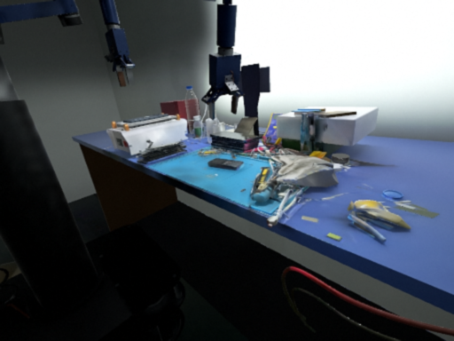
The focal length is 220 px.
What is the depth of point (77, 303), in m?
0.653
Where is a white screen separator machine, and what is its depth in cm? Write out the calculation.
Position in the image: (165, 132)
Edges: (110, 140), (187, 130)
Span in pixels = sqrt((187 - 110)^2 + (140 - 130)^2) = 78 px
True span: about 30.7 cm
Distance = focal length * true span / span in pixels = 220 * 30.7 / 78 = 86.6 cm
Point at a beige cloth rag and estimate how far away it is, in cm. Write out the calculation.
Position in the image: (324, 178)
Edges: (279, 169), (334, 172)
Span in pixels = sqrt((334 - 279)^2 + (172 - 169)^2) = 55 px
True span: about 10.8 cm
Distance = focal length * true span / span in pixels = 220 * 10.8 / 55 = 43.2 cm
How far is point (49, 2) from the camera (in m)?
0.856
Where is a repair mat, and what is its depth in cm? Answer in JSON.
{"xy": [243, 178], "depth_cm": 51.8}
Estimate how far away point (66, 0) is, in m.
0.893
